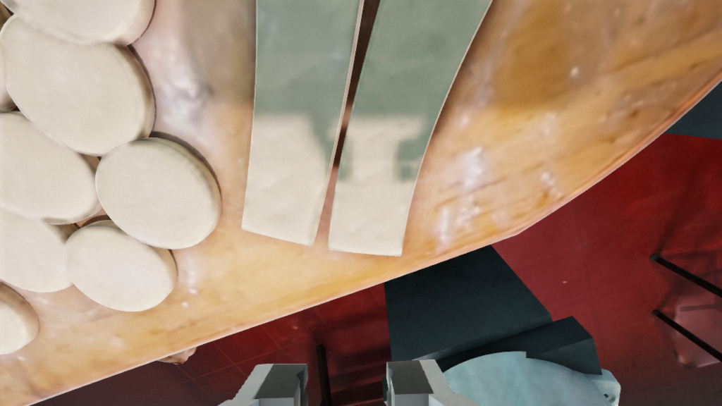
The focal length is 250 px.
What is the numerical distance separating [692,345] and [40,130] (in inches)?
83.24

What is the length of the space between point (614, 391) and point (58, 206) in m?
0.422

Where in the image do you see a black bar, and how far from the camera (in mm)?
(717, 290), 799 mm

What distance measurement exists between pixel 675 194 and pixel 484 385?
1.249m

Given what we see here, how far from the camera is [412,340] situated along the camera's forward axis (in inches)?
9.57

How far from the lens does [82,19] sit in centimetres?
12.0

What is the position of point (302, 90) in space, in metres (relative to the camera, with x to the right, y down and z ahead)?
(-0.031, -0.058, 0.131)

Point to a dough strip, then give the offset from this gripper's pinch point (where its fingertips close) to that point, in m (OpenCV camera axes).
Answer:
(405,101), offset (0.028, -0.110, 0.054)

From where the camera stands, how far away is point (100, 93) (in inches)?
5.28

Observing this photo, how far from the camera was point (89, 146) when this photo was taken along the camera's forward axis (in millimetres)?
145

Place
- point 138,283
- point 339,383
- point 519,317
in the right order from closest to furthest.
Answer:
point 138,283 → point 519,317 → point 339,383

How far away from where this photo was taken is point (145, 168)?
14.9 cm

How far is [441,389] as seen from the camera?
6.2 cm

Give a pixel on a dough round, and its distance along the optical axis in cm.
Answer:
[100, 252], 17.2 cm

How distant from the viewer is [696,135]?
0.480 metres

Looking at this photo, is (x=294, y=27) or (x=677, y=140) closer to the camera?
(x=294, y=27)

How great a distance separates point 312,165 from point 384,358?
1.342m

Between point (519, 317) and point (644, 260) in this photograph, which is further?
point (644, 260)

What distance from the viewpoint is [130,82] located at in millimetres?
132

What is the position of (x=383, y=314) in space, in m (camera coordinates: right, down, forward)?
(0.102, 0.496, 1.124)
